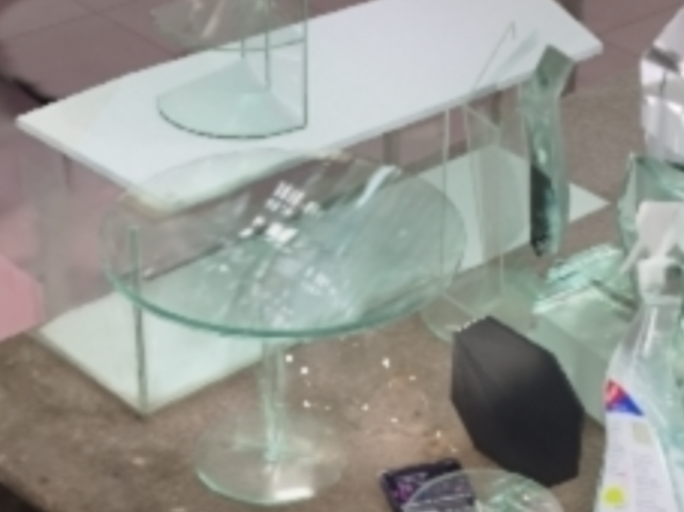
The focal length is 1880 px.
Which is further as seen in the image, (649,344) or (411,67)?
(411,67)

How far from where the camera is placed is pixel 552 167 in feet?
5.565

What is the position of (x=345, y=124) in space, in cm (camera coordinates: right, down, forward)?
(0.3, -11.9, 171.4)

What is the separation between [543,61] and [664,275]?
293 millimetres

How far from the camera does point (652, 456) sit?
1.446 meters

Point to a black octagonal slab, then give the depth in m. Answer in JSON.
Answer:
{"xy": [525, 377], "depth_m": 1.529}

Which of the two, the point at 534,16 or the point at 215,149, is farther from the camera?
the point at 534,16

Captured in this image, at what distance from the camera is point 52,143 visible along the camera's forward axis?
1.689 metres

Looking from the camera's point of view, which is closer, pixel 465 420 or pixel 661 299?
pixel 661 299

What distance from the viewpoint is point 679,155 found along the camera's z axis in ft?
6.318

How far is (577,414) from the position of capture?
1.498m

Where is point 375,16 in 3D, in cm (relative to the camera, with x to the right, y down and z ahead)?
(3.4, -24.4, 192.3)

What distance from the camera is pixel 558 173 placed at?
1.715m

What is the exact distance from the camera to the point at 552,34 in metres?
1.892

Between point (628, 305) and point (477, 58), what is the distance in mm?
306

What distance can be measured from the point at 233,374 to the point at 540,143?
348mm

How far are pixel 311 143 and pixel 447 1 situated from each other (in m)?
0.350

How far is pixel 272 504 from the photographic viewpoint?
1.553 metres
